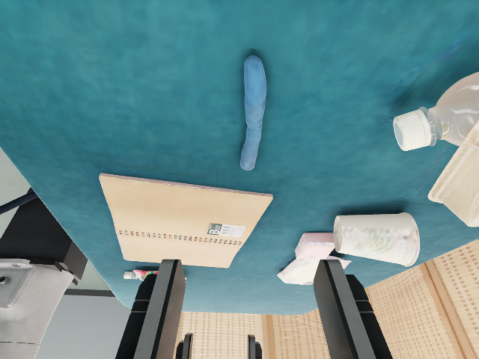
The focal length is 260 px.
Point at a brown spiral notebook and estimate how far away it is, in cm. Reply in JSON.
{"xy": [212, 235], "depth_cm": 42.9}
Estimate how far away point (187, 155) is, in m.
0.279
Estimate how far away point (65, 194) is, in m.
0.341
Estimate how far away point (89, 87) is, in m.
0.212
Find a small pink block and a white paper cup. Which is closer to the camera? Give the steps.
Small pink block: at (325, 241), depth ≈ 42.3 cm
White paper cup: at (361, 234), depth ≈ 34.9 cm
Compare the depths: 34.9 < 42.3
Answer: white paper cup
